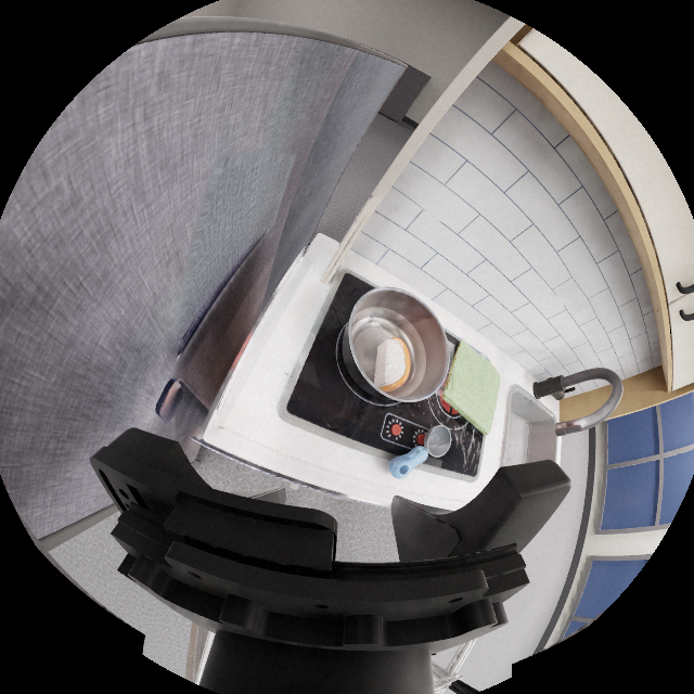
Is the surface at (261, 204) nearer to the camera than the surface at (68, 405), or the other way round?
[a] the surface at (68, 405) [b] the surface at (261, 204)
[a] the surface at (68, 405)
what depth is the green towel at (472, 388) at
[a] 58.2 cm [b] 31.5 cm
[b] 31.5 cm
I'd like the distance from the camera to the surface at (611, 344).
[a] 26.6 cm [b] 37.9 cm [c] 18.7 cm [d] 54.0 cm
[a] 26.6 cm
Give me the range from the camera to the surface at (304, 68).
[a] 4.7 cm [b] 2.9 cm [c] 12.3 cm [d] 7.6 cm
[c] 12.3 cm
Depth of the surface at (499, 334) from the viewer?
[a] 25.6 cm [b] 36.8 cm [c] 52.9 cm [d] 17.8 cm
[b] 36.8 cm
Tell me the distance from the viewpoint to the surface at (511, 140).
[a] 9.0 cm [b] 13.9 cm
[b] 13.9 cm
What's the depth of the surface at (453, 253) in this frame?
[a] 46.2 cm [b] 27.7 cm
[b] 27.7 cm
